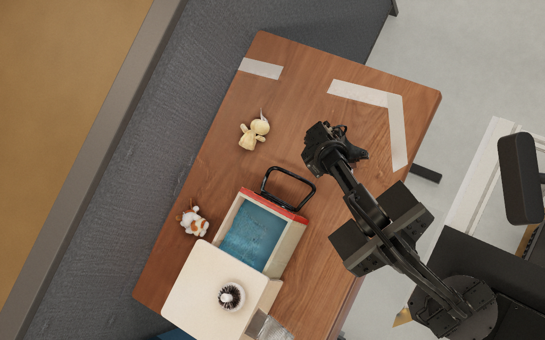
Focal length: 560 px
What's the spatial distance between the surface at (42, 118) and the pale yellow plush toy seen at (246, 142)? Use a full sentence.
The actual distance between the surface at (42, 118) and the pale yellow plush toy seen at (246, 142) is close to 23.9 inches.
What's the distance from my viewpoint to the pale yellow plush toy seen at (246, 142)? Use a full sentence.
The z-distance from the camera to the pale yellow plush toy seen at (246, 142) is 42.2 inches.
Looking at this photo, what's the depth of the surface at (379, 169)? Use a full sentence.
Measured from the camera, the surface at (379, 169) is 39.3 inches away.
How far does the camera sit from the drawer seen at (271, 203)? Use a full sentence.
The estimated depth of the drawer seen at (271, 203) from the camera is 37.8 inches.
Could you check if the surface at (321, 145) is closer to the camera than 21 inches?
No.
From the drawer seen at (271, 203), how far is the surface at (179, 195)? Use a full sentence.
distance from the drawer seen at (271, 203) to the surface at (179, 195) is roughly 9.8 inches
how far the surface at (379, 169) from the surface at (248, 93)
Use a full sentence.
The 3D distance between the surface at (379, 169) and the surface at (248, 93) comes to 12.1 inches.
